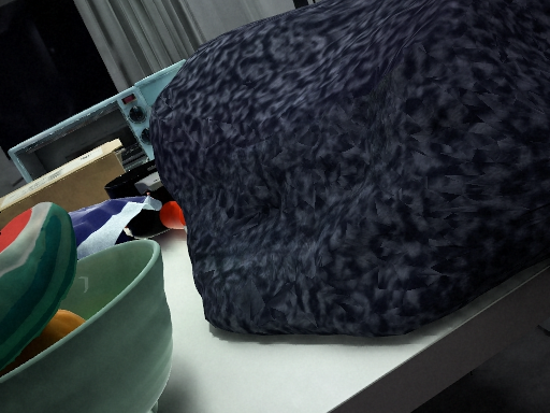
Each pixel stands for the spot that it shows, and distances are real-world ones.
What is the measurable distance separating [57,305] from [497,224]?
0.219 metres

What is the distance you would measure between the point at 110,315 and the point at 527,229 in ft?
0.654

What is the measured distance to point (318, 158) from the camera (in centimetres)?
36.1

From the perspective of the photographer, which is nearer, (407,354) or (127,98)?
(407,354)

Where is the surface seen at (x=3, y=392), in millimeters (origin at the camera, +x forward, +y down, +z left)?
(249, 79, 116)

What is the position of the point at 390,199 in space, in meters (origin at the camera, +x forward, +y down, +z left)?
(0.303, -0.004, -0.060)

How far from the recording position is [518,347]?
1.446 m

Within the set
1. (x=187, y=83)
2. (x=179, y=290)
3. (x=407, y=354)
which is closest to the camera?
(x=407, y=354)

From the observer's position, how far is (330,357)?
31.4 centimetres

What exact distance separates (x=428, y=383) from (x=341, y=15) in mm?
273

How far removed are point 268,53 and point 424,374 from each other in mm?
268

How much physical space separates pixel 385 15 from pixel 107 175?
0.744 m

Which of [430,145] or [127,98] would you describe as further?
[127,98]

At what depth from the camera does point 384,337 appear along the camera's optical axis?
0.308 m

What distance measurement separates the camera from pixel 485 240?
0.900 ft

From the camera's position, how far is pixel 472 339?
0.291 m

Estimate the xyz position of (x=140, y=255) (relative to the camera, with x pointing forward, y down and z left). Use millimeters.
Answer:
(373, 31, 87)

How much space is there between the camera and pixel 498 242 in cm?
27.3

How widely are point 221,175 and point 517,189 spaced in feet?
0.754

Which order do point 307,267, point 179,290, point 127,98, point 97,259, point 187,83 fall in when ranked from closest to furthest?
point 307,267, point 97,259, point 187,83, point 179,290, point 127,98

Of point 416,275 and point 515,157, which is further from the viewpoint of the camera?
point 416,275

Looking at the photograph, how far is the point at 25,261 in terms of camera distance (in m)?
0.274

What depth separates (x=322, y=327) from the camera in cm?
32.5
